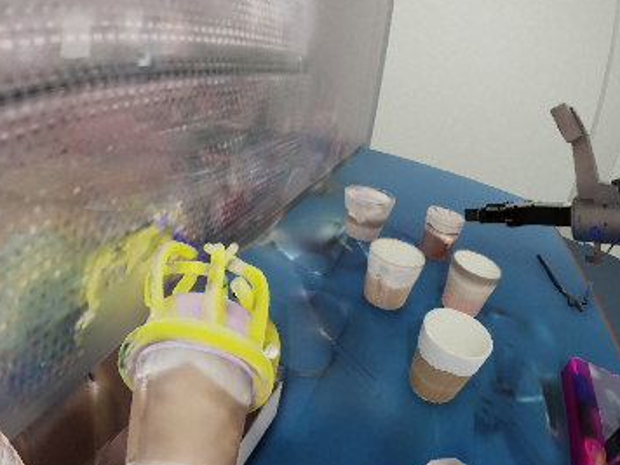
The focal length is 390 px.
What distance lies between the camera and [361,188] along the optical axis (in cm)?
62.8

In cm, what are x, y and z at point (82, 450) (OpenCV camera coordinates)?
(-13.7, 12.9, 17.9)

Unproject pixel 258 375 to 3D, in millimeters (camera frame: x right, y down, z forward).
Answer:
(-28, 80, 207)

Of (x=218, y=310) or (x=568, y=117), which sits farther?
(x=568, y=117)

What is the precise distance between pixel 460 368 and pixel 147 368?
0.800ft

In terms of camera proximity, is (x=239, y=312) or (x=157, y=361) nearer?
(x=157, y=361)

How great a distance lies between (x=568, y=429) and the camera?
307mm

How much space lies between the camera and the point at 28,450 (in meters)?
0.16

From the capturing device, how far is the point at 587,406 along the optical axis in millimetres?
304

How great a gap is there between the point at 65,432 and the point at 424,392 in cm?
29.5

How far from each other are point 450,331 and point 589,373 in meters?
0.20

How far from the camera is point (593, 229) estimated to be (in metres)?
0.39

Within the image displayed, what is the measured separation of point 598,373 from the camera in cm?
35.3

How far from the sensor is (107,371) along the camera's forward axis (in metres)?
0.23

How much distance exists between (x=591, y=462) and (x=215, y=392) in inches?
13.18

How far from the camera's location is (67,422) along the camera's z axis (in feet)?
0.62

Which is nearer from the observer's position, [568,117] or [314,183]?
[568,117]
